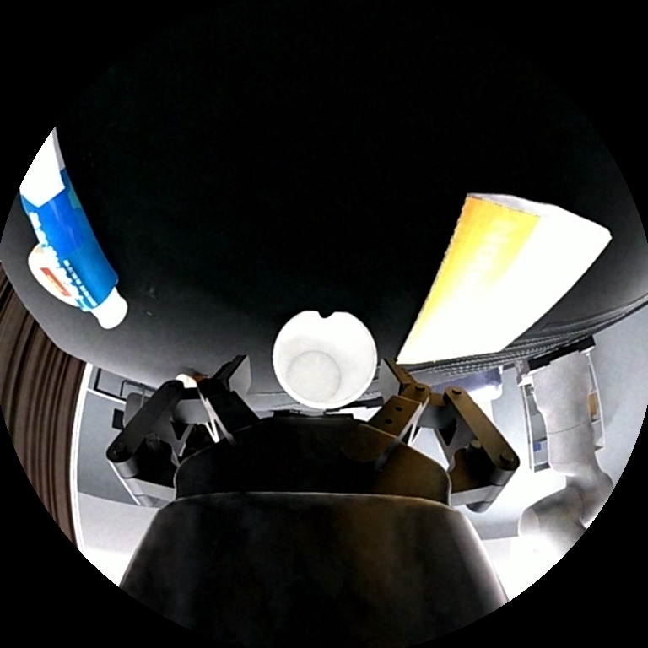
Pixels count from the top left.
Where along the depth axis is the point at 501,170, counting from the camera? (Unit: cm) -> That's 6.3 centimeters.
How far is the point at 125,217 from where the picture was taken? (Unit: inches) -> Maybe 3.2 inches.
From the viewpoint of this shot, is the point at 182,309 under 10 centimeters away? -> Nope.
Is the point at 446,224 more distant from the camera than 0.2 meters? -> Nope.
